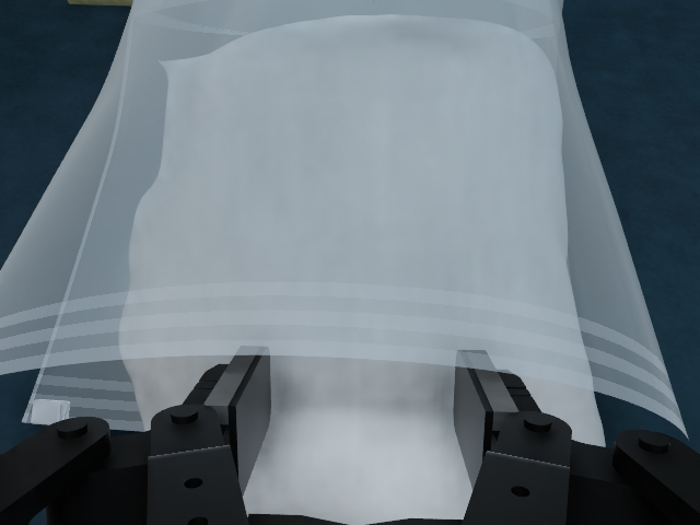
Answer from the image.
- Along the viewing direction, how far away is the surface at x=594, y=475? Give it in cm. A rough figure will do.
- The surface at x=594, y=475 sits about 10 cm away.
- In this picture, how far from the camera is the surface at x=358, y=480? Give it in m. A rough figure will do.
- That's 0.16 m.
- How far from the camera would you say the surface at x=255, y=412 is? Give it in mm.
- The surface at x=255, y=412 sits about 139 mm away.
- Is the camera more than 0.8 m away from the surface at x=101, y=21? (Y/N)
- N.
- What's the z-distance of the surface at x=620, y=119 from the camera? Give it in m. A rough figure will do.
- About 0.33 m.
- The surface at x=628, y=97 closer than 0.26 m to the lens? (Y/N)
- N.
